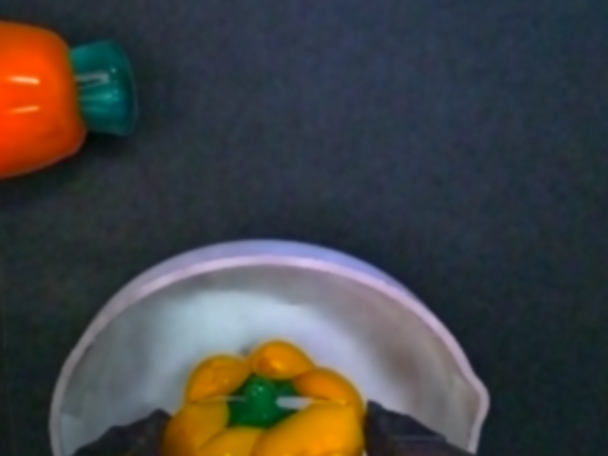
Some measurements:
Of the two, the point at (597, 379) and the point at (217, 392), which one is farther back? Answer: the point at (597, 379)
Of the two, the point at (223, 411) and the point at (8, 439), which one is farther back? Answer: the point at (8, 439)
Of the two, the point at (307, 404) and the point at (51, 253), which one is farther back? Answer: the point at (51, 253)
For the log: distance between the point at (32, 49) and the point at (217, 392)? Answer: 0.095 meters
